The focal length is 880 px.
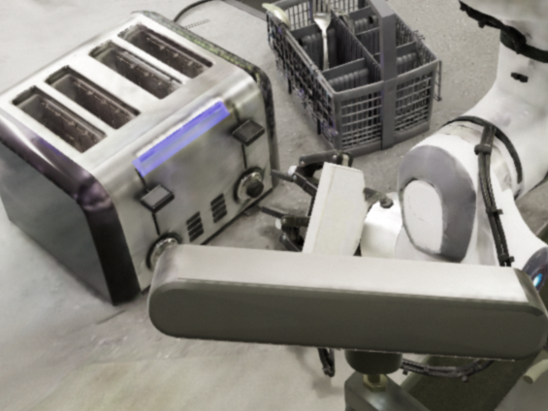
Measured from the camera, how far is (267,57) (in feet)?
4.37

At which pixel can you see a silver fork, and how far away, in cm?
[325, 16], 119.5 cm

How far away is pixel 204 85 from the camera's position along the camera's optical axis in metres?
1.00

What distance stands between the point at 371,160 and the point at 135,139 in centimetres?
35.3

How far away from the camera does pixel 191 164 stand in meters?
0.98

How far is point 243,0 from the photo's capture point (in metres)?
1.45

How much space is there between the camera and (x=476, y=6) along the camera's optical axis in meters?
0.67

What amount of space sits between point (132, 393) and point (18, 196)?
278 mm

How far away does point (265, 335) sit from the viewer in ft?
1.25

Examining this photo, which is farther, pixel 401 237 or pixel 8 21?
pixel 8 21

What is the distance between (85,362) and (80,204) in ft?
0.62

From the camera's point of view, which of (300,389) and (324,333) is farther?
(300,389)

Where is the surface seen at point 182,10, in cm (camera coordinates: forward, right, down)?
(142.3, -14.7, -31.5)

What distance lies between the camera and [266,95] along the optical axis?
1.02 metres

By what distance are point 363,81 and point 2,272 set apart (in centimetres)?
51.5

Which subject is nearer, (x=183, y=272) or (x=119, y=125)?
(x=183, y=272)

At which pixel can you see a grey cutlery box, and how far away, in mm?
(384, 63), 1067 mm

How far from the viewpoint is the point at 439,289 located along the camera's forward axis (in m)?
0.38

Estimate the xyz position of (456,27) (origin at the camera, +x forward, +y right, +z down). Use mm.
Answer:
(1349, 279, -272)
